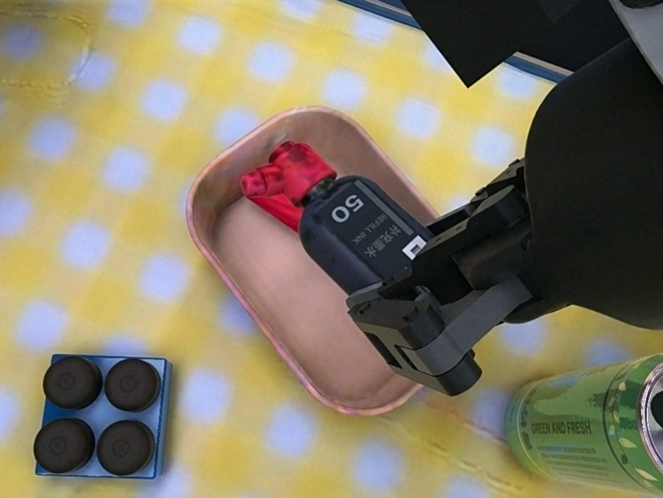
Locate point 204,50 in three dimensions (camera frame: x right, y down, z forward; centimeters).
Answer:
(-8.8, -13.7, 42.8)

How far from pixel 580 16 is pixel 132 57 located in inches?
14.19

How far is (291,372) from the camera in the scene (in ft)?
1.222

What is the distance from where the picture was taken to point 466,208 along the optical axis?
26.8 centimetres

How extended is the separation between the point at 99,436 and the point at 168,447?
0.040 metres

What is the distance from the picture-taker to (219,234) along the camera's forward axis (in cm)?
38.7

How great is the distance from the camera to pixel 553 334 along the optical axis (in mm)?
393

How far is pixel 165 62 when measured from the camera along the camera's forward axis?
0.423 m

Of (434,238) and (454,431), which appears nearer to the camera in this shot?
(434,238)

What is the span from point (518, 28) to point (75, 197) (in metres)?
0.337

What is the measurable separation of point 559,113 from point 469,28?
0.044 m

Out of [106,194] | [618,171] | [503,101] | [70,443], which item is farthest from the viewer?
[503,101]

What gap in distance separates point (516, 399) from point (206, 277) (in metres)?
0.196

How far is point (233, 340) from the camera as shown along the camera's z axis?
375 mm

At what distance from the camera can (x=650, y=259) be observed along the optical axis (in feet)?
0.456

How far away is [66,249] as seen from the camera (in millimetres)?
381

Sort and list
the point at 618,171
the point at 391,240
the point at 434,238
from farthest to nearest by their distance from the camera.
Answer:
the point at 391,240 > the point at 434,238 > the point at 618,171

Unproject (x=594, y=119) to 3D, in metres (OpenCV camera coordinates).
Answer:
(0.059, -0.029, 0.144)

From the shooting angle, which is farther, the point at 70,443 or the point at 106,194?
the point at 106,194

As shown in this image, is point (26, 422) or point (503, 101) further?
point (503, 101)

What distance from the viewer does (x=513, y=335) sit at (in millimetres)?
390

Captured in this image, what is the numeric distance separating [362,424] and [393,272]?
0.444ft

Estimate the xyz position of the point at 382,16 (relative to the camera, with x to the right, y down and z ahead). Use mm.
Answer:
(36, -165, 447)
